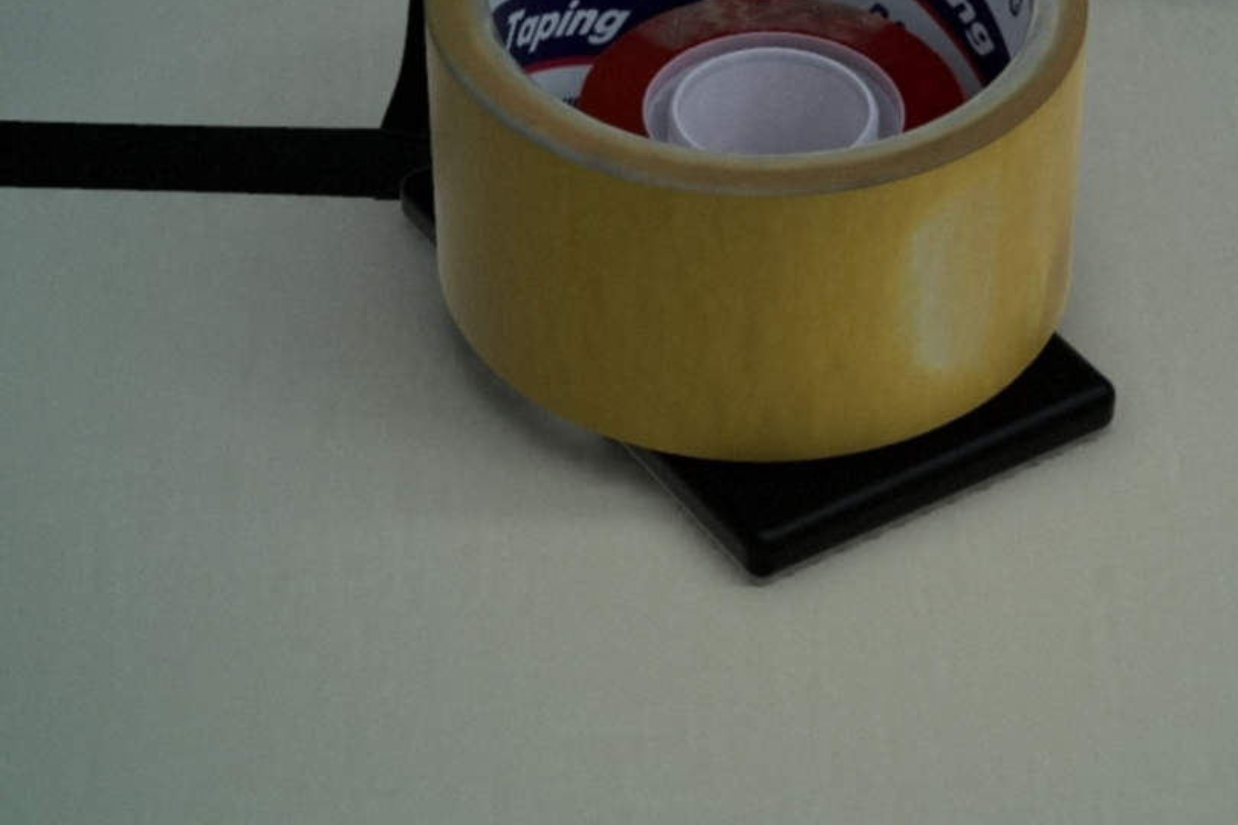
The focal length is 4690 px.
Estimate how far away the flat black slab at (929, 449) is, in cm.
67.0
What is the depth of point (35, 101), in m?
0.712
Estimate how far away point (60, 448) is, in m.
0.653
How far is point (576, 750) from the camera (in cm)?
61.1
